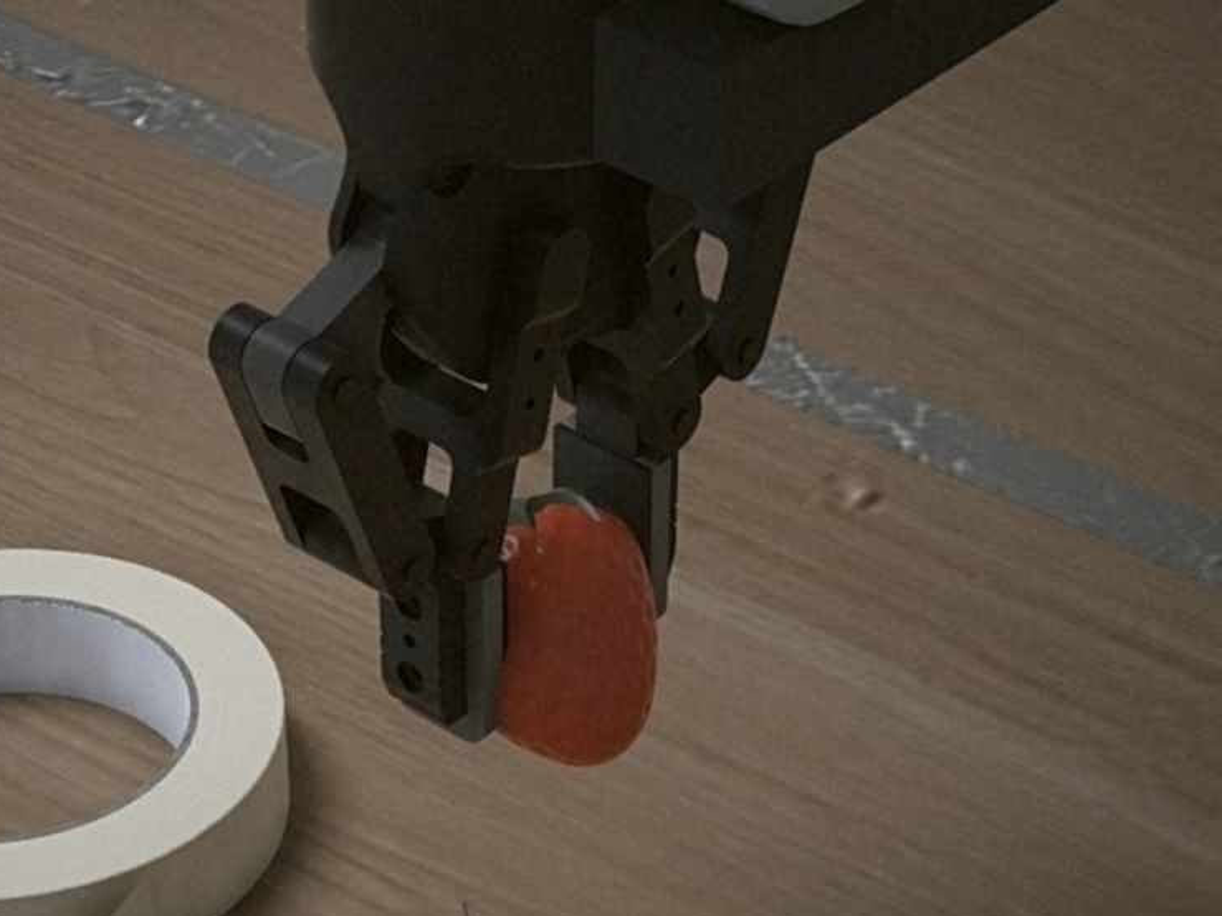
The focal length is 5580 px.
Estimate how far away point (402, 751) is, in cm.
113.4
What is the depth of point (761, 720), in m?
1.139
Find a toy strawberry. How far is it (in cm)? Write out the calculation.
Position in the image: (556, 619)
Edges: (575, 766), (580, 492)
Size in the image = √((580 - 575)² + (766 - 492)²) = 274 px
True size ≈ 4.9 cm
Distance from the camera = focal length · true size / size in the image = 5580 · 4.9 / 274 = 99.8 cm
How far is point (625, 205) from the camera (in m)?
0.942
